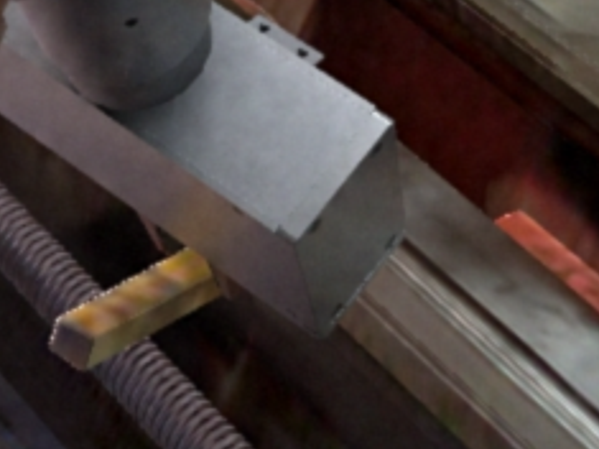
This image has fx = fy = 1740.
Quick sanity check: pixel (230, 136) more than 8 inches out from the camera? yes
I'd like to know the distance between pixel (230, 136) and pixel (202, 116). roughly 0.4 inches
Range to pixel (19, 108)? roughly 21.2 inches
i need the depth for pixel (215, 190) roughly 18.0 inches
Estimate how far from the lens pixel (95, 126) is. roughly 19.2 inches
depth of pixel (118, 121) roughly 18.4 inches
